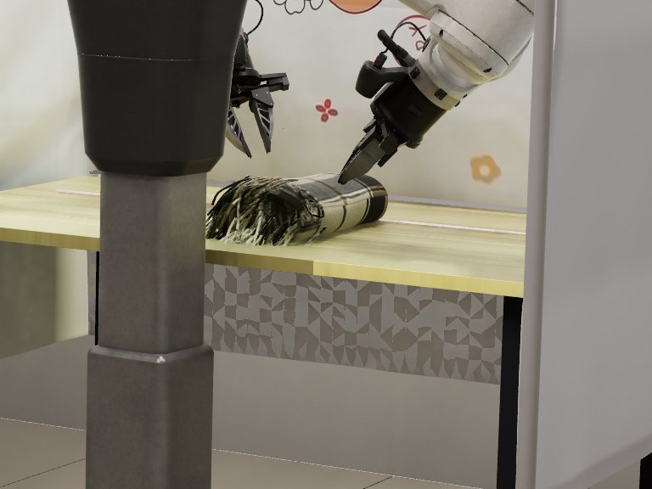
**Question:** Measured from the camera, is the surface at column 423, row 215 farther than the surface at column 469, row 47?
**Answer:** Yes

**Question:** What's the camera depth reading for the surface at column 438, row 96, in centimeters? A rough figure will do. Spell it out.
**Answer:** Three hundred nineteen centimetres

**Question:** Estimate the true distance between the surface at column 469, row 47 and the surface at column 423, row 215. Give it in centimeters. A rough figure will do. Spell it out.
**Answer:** Seventy-nine centimetres

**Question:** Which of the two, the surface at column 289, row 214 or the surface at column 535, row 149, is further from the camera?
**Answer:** The surface at column 289, row 214

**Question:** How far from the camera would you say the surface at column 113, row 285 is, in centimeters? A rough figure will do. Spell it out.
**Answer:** Three hundred twelve centimetres

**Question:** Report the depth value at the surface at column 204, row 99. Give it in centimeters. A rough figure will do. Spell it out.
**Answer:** Three hundred seven centimetres

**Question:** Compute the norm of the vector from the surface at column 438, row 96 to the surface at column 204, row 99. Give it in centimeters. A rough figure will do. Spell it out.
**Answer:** Thirty-one centimetres

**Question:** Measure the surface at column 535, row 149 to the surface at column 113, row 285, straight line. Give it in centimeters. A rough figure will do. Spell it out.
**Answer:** Sixty-two centimetres

